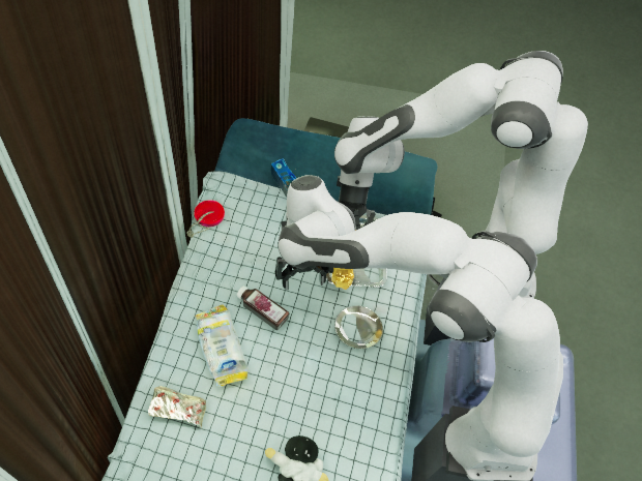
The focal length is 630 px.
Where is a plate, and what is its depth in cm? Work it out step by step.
Position in the image: (367, 320)
Opposite edges: (334, 327), (383, 327)
Span in pixels = 383 - 334 = 49 px
True span ≈ 13.5 cm
Distance from the camera = focal length * true span / span in pixels = 630 * 13.5 / 49 = 173.6 cm
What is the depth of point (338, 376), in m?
1.68
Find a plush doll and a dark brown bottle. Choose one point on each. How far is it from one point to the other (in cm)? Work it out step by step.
Plush doll: at (301, 471), depth ≈ 149.1 cm
Dark brown bottle: at (270, 318), depth ≈ 172.3 cm
Difference in the image plane ≈ 36.1 cm
Depth difference = 172.3 - 149.1 = 23.2 cm
Distance = sqrt(difference in the image plane^2 + depth difference^2) = sqrt(36.1^2 + 23.2^2) = 42.9 cm
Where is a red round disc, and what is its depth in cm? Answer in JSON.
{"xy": [216, 211], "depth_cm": 192.2}
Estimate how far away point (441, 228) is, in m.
1.09
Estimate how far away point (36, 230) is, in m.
1.20
